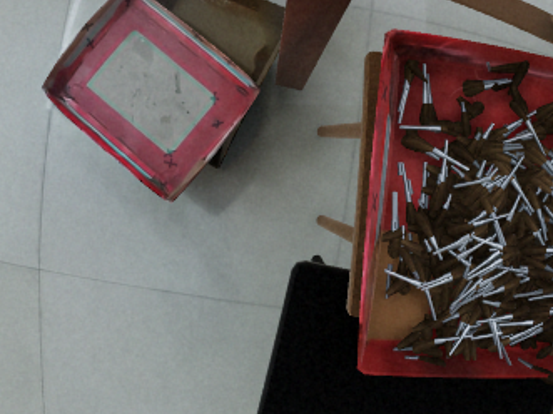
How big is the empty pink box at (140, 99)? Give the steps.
Real span ≈ 25.3 cm
Endpoints: (100, 148), (197, 32)
Apparent span = √((197 − 100)² + (148 − 32)²) = 151 px
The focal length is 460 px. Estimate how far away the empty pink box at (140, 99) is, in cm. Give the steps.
Distance from the camera = focal length × real span ÷ apparent span = 460 × 25.3 ÷ 151 = 77.1 cm
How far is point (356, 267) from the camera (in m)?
0.372
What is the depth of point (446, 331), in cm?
32.1
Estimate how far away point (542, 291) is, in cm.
31.1
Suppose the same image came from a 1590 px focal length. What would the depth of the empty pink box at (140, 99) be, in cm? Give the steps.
Distance from the camera = focal length × real span ÷ apparent span = 1590 × 25.3 ÷ 151 = 266.4 cm
